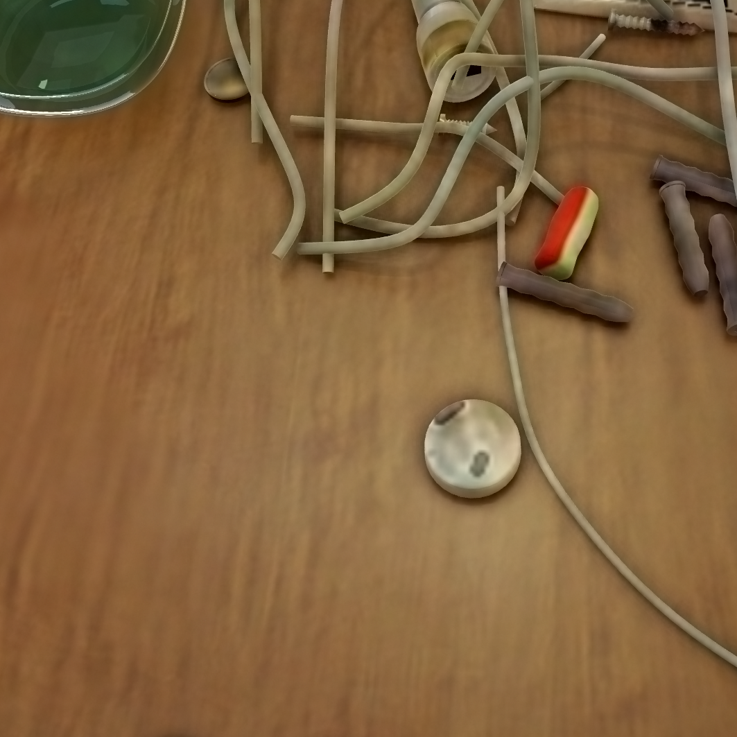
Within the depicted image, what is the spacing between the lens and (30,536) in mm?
239

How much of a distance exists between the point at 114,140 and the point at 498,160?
0.130 m

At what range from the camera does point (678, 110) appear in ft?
0.818

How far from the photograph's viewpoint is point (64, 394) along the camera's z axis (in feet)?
0.840

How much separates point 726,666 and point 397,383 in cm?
11.1

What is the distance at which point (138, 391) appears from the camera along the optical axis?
0.254 metres

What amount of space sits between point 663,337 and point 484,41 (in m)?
0.106

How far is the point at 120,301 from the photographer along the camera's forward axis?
268 mm

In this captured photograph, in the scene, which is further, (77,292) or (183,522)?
(77,292)

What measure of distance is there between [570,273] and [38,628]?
6.93 inches

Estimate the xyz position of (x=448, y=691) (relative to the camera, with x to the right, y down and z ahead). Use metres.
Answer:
(0.020, 0.079, 0.208)

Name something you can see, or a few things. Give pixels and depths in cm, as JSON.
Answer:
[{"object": "grey wall plug", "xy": [730, 290], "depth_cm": 23.7}, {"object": "off-white disc", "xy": [460, 444], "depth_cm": 22.4}]

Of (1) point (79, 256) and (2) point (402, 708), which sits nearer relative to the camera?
(2) point (402, 708)

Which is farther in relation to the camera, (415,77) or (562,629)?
(415,77)

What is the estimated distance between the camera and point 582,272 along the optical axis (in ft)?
0.827

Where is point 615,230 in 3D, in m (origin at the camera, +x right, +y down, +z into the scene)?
(0.074, -0.041, 0.257)

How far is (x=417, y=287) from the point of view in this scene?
25.7 centimetres

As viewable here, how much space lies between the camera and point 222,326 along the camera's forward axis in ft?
0.851
